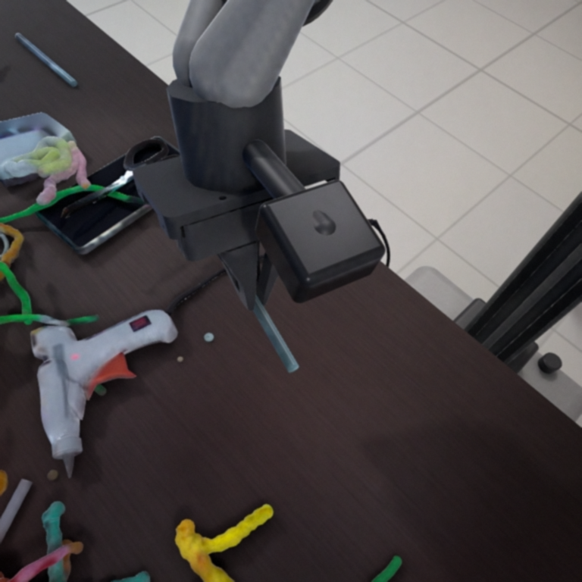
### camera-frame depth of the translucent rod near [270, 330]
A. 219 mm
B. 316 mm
B

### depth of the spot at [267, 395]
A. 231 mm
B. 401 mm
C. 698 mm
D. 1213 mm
B

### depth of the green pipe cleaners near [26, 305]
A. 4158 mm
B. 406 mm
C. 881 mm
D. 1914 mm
B

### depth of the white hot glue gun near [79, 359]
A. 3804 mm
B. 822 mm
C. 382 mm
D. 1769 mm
C

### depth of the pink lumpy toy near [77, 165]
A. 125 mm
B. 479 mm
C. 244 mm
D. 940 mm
B

